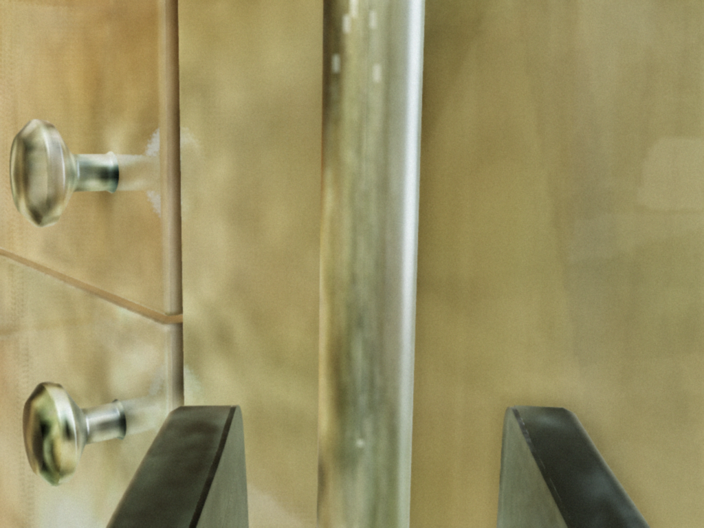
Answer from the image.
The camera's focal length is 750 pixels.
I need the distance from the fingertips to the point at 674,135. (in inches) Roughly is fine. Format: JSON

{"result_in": 2}

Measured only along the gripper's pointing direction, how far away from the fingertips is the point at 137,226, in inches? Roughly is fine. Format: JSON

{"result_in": 5}

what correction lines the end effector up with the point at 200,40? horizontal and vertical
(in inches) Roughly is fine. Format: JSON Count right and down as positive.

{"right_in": -1, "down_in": -2}

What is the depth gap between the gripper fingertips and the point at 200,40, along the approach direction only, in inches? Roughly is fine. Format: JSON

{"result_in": 4}

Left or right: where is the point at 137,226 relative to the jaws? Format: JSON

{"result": "left"}

